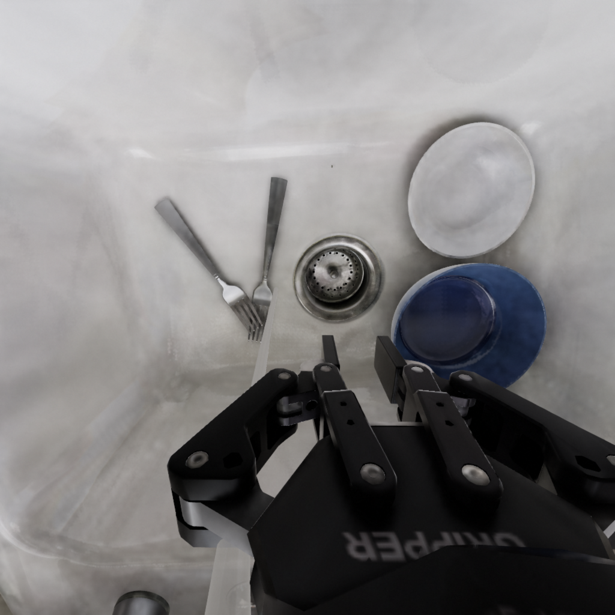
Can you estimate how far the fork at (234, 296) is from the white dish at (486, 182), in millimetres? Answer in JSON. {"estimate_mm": 332}
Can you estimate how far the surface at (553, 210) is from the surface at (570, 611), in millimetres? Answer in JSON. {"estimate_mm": 395}
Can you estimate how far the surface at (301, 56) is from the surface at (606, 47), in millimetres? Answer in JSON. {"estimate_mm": 225}
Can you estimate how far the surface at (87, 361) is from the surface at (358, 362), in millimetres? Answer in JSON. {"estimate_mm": 314}
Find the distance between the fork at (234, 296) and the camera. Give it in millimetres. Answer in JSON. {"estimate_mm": 362}
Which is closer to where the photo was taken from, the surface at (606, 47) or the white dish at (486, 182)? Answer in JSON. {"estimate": "surface at (606, 47)"}
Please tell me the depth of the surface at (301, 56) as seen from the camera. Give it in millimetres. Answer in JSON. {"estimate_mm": 192}
